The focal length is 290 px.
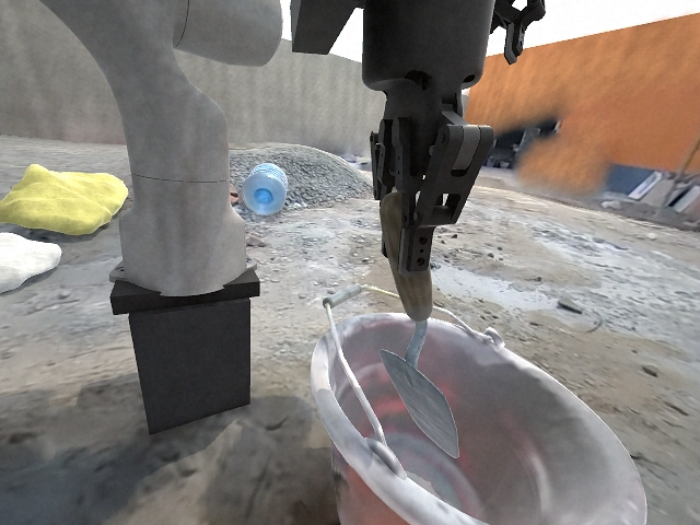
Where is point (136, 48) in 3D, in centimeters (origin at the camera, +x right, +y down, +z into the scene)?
(-19.8, -19.8, 26.8)

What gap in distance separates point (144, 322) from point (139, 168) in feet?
0.593

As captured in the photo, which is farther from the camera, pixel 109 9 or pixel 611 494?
pixel 109 9

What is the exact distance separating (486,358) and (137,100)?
0.512 metres

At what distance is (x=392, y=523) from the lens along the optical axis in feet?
0.744

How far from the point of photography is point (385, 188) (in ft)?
0.747

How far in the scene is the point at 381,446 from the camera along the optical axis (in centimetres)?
20.9

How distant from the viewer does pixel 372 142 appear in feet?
0.822

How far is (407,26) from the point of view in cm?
14.8

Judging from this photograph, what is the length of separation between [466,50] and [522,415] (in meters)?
0.393

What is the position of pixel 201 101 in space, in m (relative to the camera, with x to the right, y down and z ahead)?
(-0.162, -0.176, 0.316)

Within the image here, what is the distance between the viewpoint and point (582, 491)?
0.830 feet

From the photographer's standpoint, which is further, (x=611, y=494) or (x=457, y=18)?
(x=611, y=494)

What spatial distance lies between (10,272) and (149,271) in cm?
81.7

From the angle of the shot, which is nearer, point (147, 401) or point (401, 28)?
point (401, 28)

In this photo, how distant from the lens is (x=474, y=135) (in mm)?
140

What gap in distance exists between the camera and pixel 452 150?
0.468ft

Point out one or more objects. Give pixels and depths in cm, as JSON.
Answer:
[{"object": "trowel", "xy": [431, 403], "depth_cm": 26.7}, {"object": "crumpled yellow sack", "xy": [41, 198], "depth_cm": 106.2}, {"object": "blue water jug", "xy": [271, 184], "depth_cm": 173.1}]
